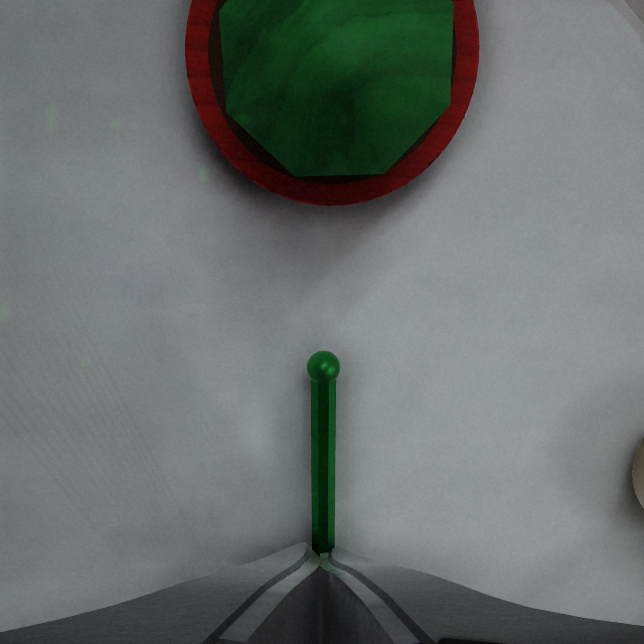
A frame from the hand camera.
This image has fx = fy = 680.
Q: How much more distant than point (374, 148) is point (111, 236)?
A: approximately 4.1 centimetres
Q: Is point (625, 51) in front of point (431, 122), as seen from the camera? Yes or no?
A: no
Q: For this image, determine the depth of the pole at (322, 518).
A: approximately 11.5 centimetres
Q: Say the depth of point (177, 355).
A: approximately 11.4 centimetres
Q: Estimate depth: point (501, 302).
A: approximately 11.1 centimetres
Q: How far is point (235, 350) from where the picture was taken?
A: approximately 11.4 centimetres
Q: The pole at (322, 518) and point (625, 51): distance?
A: approximately 8.6 centimetres
